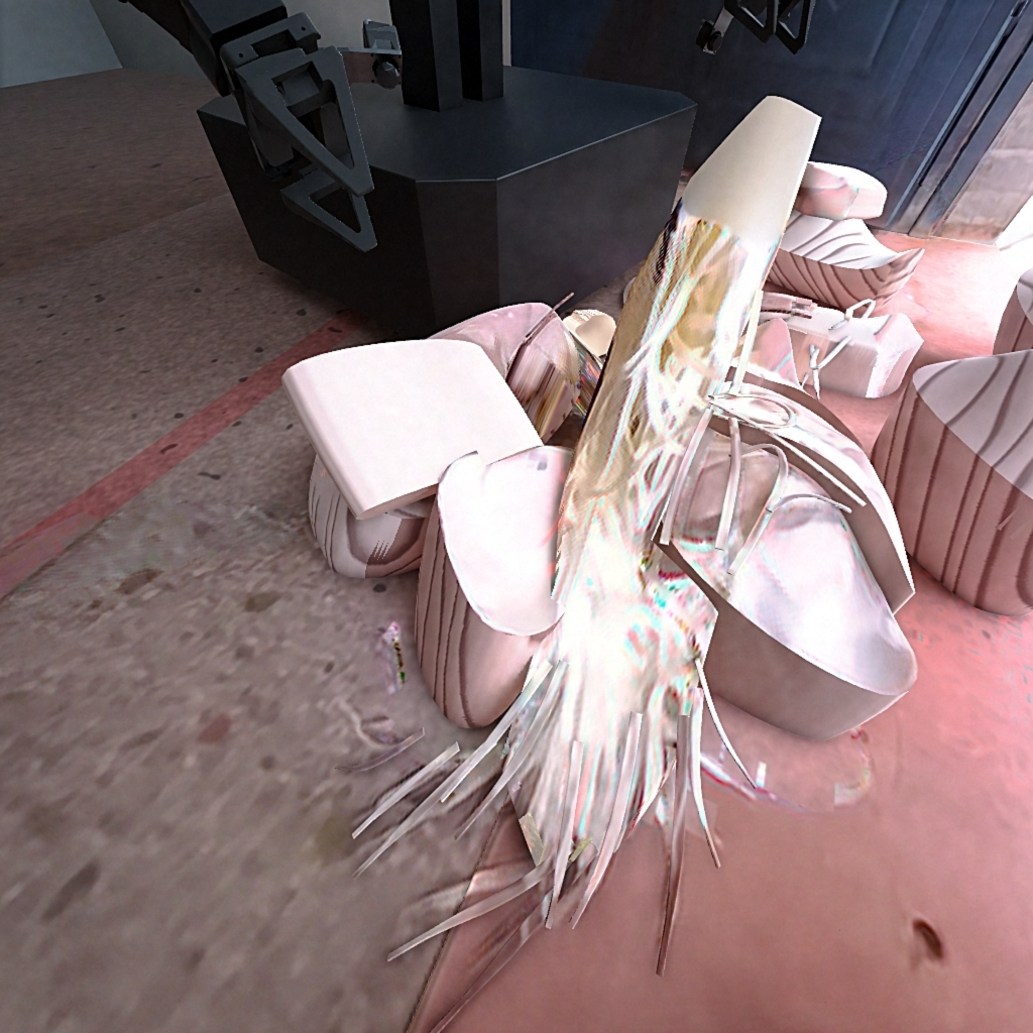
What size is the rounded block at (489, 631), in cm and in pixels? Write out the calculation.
Actual size ≈ 21.9 cm
Edge pixels: (486, 725), (496, 462)
Size in the image = sqrt((496 - 486)^2 + (725 - 462)^2) = 263 px
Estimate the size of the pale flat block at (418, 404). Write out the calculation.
Actual size ≈ 17.9 cm
Edge pixels: (315, 450), (497, 370)
Size in the image = sqrt((497 - 315)^2 + (450 - 370)^2) = 199 px
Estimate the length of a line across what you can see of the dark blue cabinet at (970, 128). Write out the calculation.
Actual size ≈ 8.8 cm
Edge pixels: (953, 116), (991, 143)
Size in the image = sqrt((991 - 953)^2 + (143 - 116)^2) = 47 px
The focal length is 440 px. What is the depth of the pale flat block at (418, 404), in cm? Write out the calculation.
Depth = focal length * actual size / size in the image = 440 * 17.9 / 199 = 39.6 cm
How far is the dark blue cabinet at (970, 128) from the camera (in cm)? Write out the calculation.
Depth = focal length * actual size / size in the image = 440 * 8.8 / 47 = 82.4 cm
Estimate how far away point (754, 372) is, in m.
0.455
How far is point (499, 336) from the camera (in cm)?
51.1
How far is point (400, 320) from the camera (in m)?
0.648
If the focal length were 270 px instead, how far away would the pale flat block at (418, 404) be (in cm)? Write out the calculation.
Depth = focal length * actual size / size in the image = 270 * 17.9 / 199 = 24.3 cm
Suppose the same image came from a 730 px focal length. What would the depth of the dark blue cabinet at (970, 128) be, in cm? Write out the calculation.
Depth = focal length * actual size / size in the image = 730 * 8.8 / 47 = 136.7 cm
